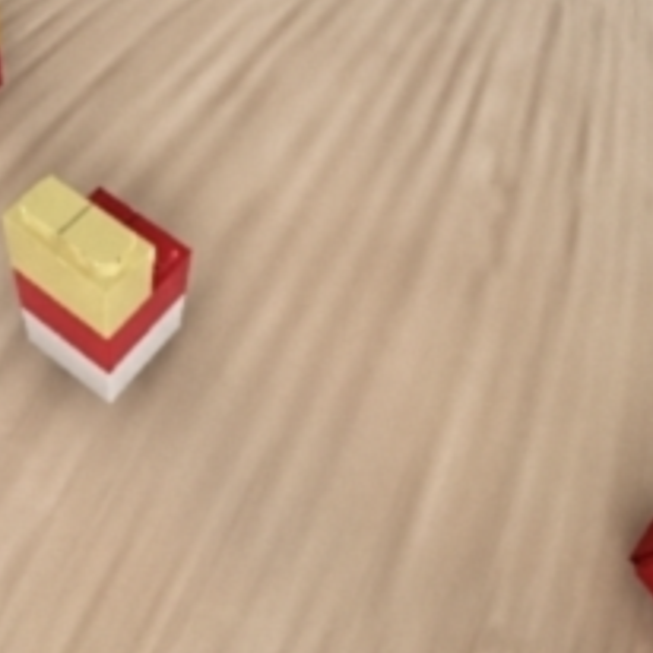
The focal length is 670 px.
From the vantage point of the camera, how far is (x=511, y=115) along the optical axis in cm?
14.3

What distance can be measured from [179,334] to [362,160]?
5.1 centimetres

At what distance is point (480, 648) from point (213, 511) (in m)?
0.042

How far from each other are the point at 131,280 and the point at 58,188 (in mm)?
13

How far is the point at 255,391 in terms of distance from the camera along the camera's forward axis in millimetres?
93

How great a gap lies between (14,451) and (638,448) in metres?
0.100

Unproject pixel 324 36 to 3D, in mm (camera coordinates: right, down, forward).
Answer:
(0, -64, 139)

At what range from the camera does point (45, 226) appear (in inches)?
2.46

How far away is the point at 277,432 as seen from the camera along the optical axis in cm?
9.1

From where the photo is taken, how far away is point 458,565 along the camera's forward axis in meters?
0.089

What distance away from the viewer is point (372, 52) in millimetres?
140

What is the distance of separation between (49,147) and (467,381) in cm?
8.0

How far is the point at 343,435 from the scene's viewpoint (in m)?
0.094

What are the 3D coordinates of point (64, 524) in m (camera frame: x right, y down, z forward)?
(-0.033, 0.025, 0.077)

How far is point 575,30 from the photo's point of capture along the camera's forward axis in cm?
17.6

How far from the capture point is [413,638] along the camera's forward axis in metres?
0.082

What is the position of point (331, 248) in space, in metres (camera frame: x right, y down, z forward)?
(0.001, -0.013, 0.109)

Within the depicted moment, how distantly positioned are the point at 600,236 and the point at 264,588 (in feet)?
0.322
